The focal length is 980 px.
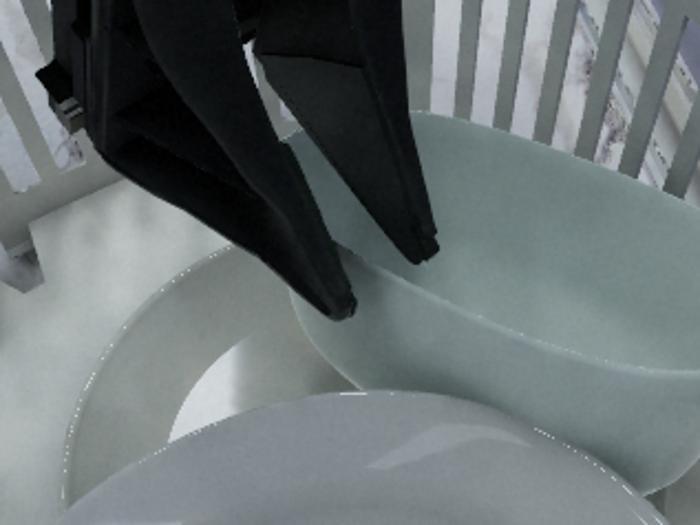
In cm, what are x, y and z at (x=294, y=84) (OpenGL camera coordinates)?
(-1.5, 4.9, -26.9)

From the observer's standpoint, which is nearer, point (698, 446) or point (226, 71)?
point (226, 71)

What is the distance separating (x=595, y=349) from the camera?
1.058ft

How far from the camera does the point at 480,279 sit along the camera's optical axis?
34.6cm

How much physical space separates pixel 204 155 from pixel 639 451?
13.3 cm

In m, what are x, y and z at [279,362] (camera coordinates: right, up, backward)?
(-0.025, -0.036, -0.352)

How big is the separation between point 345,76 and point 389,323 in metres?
0.070

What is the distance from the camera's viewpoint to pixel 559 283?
330mm

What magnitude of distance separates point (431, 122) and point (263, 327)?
97 millimetres

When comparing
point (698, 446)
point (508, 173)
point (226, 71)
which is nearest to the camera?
point (226, 71)

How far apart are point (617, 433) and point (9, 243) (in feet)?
0.885

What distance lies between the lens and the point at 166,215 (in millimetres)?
409

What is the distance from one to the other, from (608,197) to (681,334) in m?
0.047

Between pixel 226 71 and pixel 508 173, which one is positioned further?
pixel 508 173

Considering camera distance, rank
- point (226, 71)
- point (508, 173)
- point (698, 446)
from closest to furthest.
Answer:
point (226, 71) < point (698, 446) < point (508, 173)

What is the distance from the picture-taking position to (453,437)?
10.30 inches

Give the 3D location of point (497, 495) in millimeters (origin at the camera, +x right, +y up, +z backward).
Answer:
(38, -61, -258)

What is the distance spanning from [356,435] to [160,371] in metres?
0.108

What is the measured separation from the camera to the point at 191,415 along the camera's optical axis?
1.113 ft

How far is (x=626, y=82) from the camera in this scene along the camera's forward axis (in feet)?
1.576

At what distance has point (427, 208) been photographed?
25.9 centimetres

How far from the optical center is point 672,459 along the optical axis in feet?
0.842
